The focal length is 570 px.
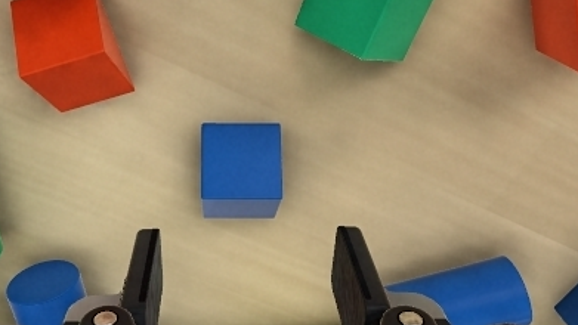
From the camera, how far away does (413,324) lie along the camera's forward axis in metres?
0.123

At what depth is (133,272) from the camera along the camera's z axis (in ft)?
0.451

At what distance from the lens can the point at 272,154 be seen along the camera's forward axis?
208 millimetres

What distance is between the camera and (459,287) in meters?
0.231

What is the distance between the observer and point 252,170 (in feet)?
0.674

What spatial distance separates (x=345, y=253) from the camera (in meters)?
0.154

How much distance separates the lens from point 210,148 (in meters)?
0.206

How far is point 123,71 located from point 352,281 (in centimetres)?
10.5

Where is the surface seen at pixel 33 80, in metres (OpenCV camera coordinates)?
(-0.083, -0.027, 0.177)

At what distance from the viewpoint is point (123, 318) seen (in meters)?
0.117

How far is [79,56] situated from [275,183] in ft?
0.261

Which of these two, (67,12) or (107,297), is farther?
(67,12)

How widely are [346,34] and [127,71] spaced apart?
0.076 meters

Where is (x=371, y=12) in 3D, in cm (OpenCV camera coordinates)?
(2.5, -4.6, 18.1)

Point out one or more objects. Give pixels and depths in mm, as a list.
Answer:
- blue block (256, 167): 206 mm

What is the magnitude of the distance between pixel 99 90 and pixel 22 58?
2.8 centimetres

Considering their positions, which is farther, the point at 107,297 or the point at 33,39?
the point at 33,39
